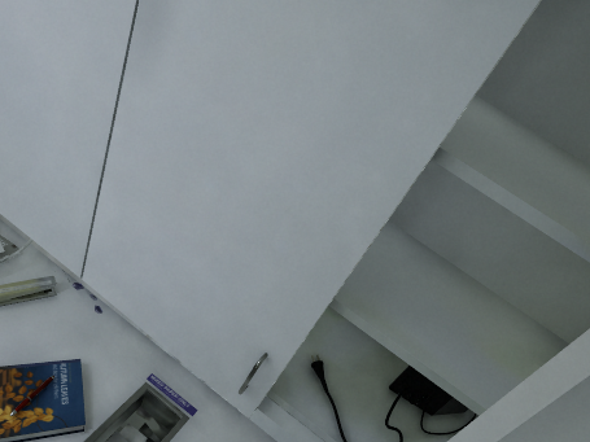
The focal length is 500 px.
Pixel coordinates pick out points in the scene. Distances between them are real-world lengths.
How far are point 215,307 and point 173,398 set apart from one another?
70.1 centimetres

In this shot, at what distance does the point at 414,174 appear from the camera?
1.935 ft

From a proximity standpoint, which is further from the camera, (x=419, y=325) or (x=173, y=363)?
(x=173, y=363)

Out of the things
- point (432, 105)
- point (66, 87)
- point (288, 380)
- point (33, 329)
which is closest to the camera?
point (432, 105)

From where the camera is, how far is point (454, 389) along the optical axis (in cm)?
72.8

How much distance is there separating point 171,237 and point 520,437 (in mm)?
638

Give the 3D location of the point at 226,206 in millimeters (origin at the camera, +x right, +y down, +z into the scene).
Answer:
(-104, -21, 750)

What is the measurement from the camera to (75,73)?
0.787m

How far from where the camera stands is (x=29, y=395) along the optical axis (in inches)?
47.83

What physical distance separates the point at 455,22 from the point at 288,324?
49.2cm

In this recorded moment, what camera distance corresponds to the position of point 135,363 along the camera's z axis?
145.1 cm

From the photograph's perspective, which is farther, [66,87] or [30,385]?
[30,385]

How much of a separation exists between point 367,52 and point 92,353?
4.031ft

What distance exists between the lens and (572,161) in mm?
774

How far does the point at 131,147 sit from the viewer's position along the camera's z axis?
79.6cm

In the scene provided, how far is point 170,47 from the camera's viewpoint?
2.242 ft

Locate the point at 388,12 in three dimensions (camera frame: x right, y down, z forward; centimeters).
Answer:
(9.9, -22.2, 53.3)

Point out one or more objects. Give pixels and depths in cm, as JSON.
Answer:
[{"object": "stapler", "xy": [47, 288], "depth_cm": 146.9}, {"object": "cabinet door", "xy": [21, 145], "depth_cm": 92.7}, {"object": "blue book", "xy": [55, 410], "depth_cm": 122.4}]
